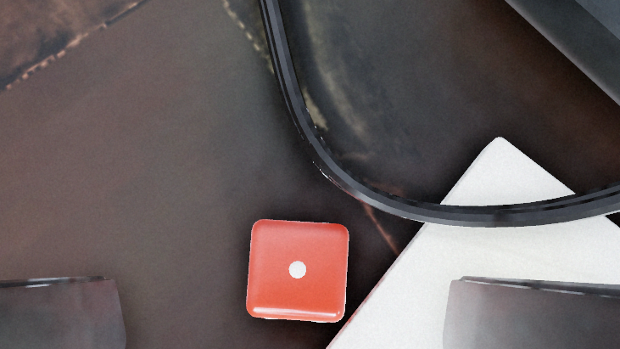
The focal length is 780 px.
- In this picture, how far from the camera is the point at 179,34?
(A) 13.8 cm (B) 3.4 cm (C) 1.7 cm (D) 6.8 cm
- A
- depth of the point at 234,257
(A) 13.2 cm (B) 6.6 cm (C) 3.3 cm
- A
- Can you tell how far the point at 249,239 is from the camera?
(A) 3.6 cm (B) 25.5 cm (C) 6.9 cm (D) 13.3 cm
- D
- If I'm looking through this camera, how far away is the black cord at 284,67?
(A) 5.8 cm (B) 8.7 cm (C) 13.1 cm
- C
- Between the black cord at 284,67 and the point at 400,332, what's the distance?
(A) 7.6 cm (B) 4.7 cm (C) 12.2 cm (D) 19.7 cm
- B
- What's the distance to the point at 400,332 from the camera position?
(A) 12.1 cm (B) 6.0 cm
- A
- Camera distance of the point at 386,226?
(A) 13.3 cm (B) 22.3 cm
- A
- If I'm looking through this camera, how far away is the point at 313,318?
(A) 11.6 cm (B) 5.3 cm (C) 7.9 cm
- A
